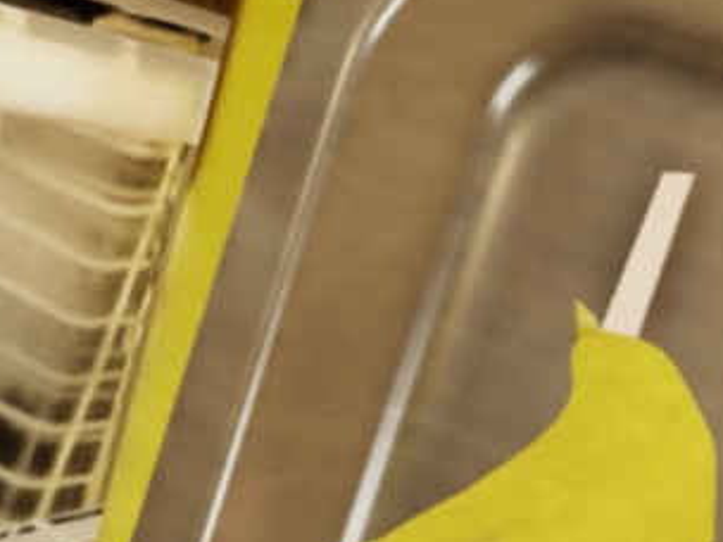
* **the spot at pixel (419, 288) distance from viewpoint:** 13.5 in
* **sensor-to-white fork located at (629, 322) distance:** 12.8 in
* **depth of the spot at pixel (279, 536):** 13.0 in
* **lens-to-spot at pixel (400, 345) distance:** 13.6 in
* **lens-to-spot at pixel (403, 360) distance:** 13.6 in
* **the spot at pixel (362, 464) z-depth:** 13.7 in
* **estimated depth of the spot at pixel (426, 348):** 13.7 in
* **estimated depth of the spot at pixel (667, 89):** 12.9 in
